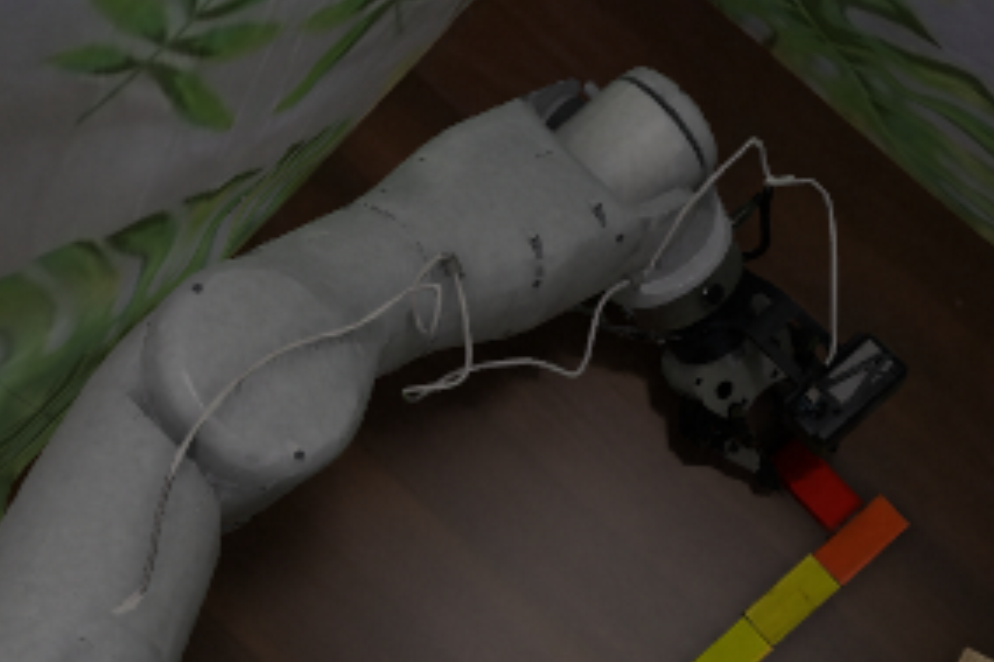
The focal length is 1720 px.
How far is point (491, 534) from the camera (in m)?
1.147
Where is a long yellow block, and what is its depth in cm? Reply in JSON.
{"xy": [799, 583], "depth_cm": 111.8}
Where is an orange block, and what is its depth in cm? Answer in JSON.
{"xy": [873, 537], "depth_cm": 111.9}
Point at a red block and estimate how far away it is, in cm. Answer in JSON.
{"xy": [813, 488], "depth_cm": 111.6}
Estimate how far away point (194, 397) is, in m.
0.713
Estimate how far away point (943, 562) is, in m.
1.130
